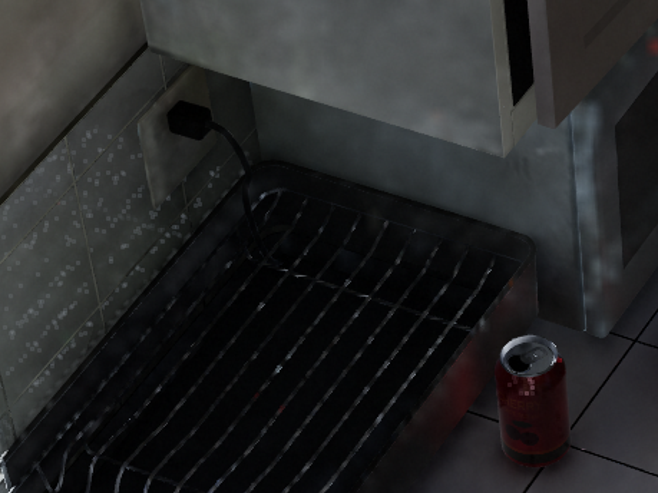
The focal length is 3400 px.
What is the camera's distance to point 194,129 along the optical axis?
10.495 feet

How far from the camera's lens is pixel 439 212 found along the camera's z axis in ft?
10.86

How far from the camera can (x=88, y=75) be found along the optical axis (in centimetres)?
309.1

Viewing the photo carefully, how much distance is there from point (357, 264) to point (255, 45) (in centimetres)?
40.4

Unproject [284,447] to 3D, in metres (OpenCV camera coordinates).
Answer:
(-0.041, 0.187, 3.157)

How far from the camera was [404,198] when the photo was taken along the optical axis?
3329 mm

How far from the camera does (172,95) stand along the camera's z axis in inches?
126.43

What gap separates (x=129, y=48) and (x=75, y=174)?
0.13 metres

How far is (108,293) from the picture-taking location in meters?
3.22

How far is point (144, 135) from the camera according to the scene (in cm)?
318.6

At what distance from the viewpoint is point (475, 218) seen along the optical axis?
3295mm

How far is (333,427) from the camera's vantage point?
10.704 feet

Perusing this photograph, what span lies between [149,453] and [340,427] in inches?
7.27

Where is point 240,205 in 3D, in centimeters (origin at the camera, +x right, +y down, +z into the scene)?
(-8.8, -4.1, 338.8)

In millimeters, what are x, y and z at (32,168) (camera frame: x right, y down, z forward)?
(-266, -70, 3044)

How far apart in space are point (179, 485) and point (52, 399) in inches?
5.93
